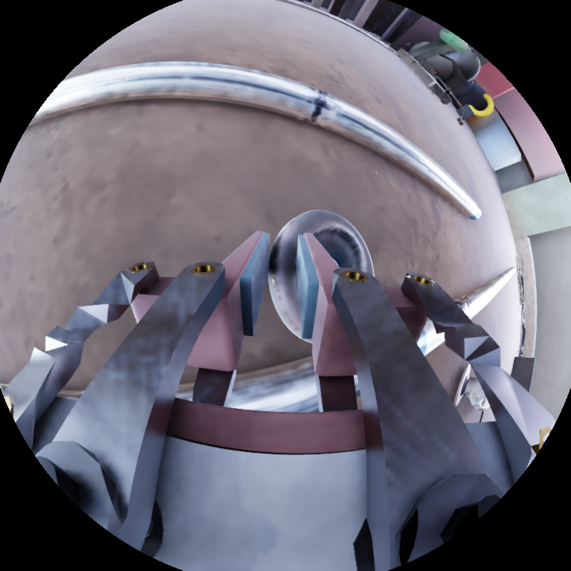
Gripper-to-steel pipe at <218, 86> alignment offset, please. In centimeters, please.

6.3 cm left, 14.6 cm up

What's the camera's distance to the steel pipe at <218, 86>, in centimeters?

12.7 cm

